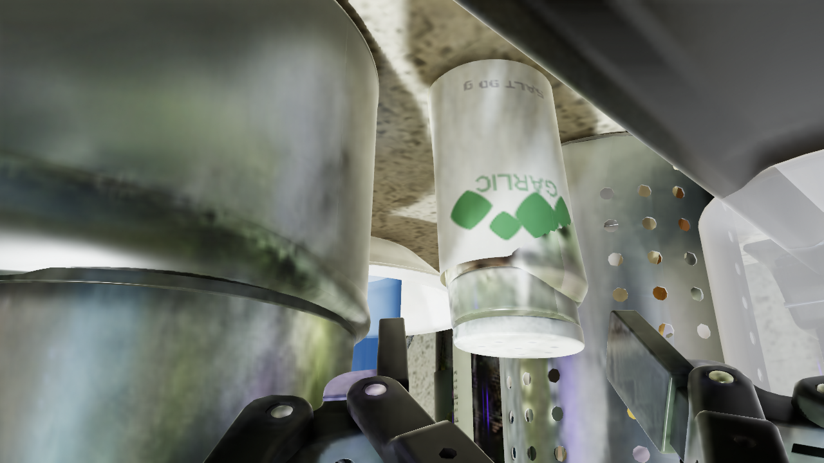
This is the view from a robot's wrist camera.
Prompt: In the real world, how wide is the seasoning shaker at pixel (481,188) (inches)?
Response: 1.8 in

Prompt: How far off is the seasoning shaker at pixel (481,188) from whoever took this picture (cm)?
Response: 18.2 cm

